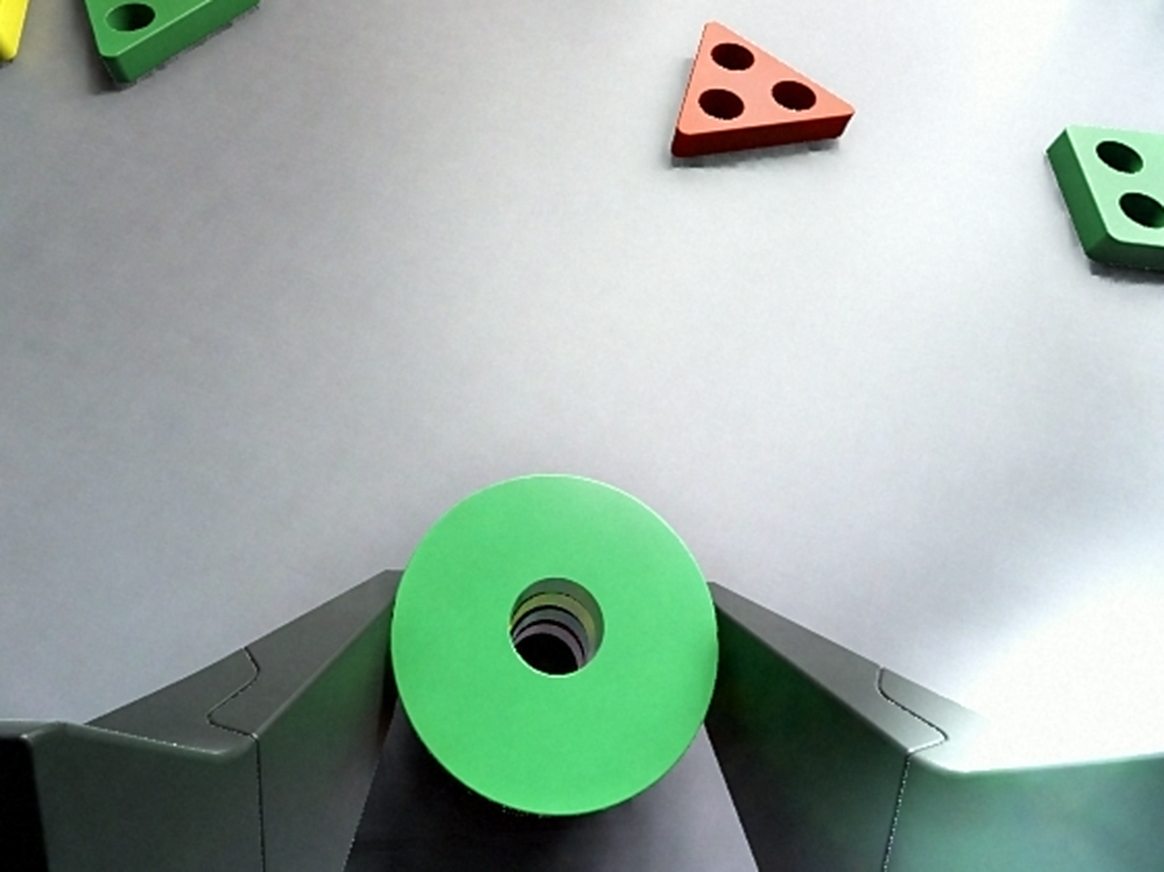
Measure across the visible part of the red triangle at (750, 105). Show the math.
Physical span ≈ 4.7 cm
Endpoints: (687, 87), (844, 132)
Span in the image = √((844 − 687)² + (132 − 87)²) = 163 px
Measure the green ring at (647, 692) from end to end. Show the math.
Physical span ≈ 4.4 cm
Endpoints: (554, 474), (554, 816)
Span in the image = 816 − 474 = 342 px
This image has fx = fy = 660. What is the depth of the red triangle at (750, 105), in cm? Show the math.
Distance = focal length × physical span / span in the image = 660 × 4.7 / 163 = 19.0 cm
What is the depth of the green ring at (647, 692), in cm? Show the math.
Distance = focal length × physical span / span in the image = 660 × 4.4 / 342 = 8.5 cm
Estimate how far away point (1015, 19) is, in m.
0.222
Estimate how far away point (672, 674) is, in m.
0.087
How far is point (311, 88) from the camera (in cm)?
18.5
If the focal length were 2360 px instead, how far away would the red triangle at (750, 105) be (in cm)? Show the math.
Distance = focal length × physical span / span in the image = 2360 × 4.7 / 163 = 68.0 cm
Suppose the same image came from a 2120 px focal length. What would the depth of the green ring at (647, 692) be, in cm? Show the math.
Distance = focal length × physical span / span in the image = 2120 × 4.4 / 342 = 27.3 cm
